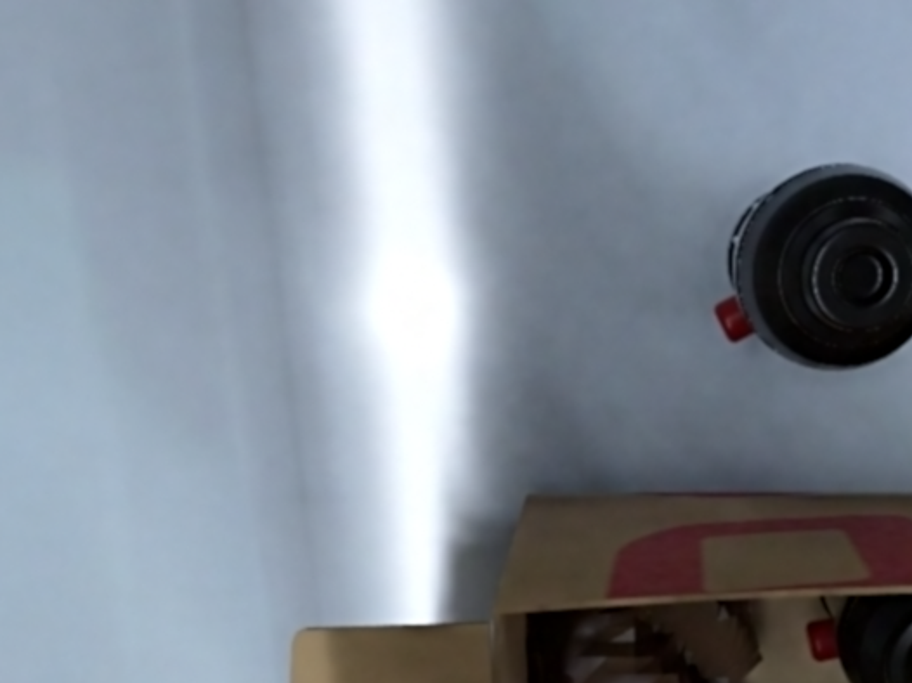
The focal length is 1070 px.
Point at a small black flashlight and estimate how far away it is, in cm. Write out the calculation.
Location: (829, 290)
Edge pixels: (808, 367), (859, 164)
Span in the image = √((859 − 808)² + (367 − 164)²) = 209 px
Physical span ≈ 3.8 cm
Distance = focal length × physical span ÷ span in the image = 1070 × 3.8 ÷ 209 = 19.5 cm
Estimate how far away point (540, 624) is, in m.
0.25
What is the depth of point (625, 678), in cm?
24.6
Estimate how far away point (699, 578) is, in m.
0.19
